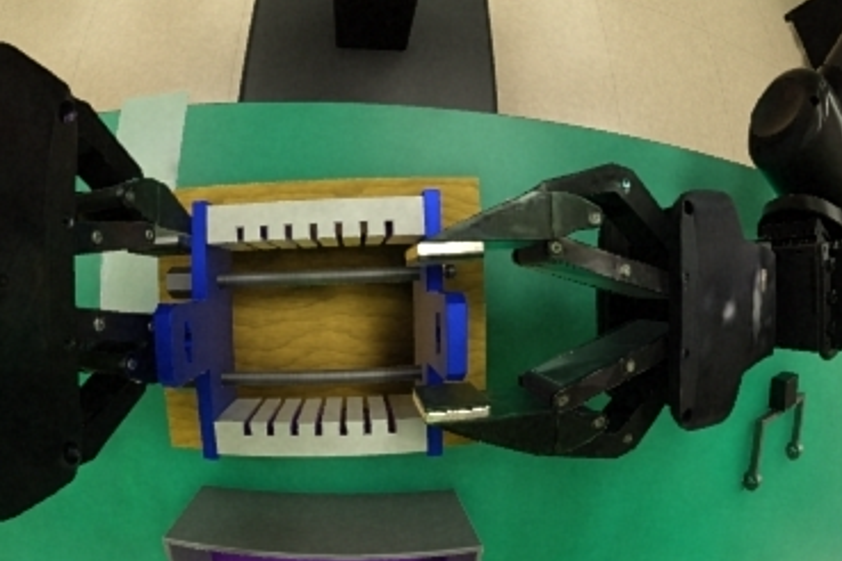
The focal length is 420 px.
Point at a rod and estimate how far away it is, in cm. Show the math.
Position in the image: (370, 377)
Edges: (221, 380), (421, 373)
Size in pixels = sqrt((421 - 221)**2 + (380 - 373)**2) = 200 px
Physical size ~ 8.1 cm
Distance = focal length * physical size / size in pixels = 420 * 8.1 / 200 = 17.0 cm
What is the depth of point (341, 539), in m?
0.167
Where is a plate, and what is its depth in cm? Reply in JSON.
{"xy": [211, 350], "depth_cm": 14.8}
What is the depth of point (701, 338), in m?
0.107
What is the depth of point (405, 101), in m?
0.837
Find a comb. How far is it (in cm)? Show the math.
Position in the image: (229, 220)
Edges: (208, 227), (424, 218)
Size in pixels = sqrt((424 - 208)**2 + (227 - 218)**2) = 216 px
Physical size ~ 7.9 cm
Distance = focal length * physical size / size in pixels = 420 * 7.9 / 216 = 15.4 cm
